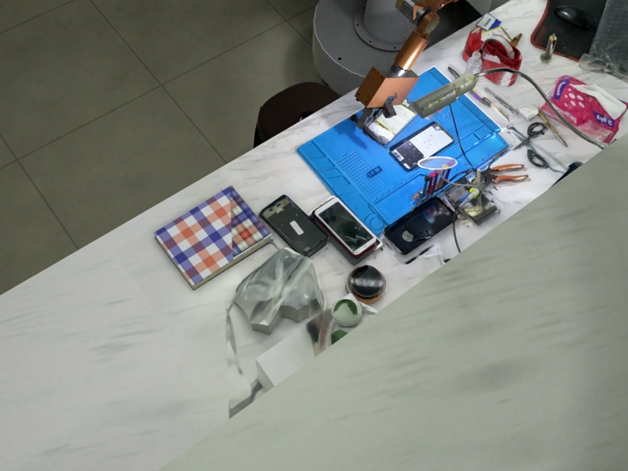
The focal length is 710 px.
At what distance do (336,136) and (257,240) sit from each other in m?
0.356

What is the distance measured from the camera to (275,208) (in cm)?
161.7

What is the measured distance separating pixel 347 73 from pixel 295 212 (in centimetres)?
93.6

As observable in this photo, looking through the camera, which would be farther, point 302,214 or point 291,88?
point 291,88

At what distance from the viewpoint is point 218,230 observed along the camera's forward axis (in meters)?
1.582

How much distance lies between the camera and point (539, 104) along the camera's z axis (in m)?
1.792

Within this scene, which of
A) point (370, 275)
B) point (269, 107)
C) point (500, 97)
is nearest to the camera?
point (370, 275)

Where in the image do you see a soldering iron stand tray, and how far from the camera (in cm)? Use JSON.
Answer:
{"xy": [480, 210], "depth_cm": 163.5}

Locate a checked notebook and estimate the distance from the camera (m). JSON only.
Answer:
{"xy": [192, 234], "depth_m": 1.575}

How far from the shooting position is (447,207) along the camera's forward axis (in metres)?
1.645

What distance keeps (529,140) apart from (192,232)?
2.806ft

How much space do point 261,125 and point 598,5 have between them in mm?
1028

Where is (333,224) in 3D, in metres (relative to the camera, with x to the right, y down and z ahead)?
(0.043, -0.025, 1.591)

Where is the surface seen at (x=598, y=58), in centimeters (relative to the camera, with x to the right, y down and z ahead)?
(75.7, -47.0, 186.9)

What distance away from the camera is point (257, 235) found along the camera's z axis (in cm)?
157.7

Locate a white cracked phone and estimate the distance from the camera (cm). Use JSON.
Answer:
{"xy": [356, 230], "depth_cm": 158.6}

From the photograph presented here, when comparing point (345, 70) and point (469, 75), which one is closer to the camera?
point (469, 75)

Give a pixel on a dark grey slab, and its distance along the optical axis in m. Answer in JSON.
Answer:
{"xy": [619, 37], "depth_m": 1.897}

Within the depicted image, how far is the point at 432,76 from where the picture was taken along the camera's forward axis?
184.2 centimetres

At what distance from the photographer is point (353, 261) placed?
1570 mm

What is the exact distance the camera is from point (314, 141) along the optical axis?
1730mm
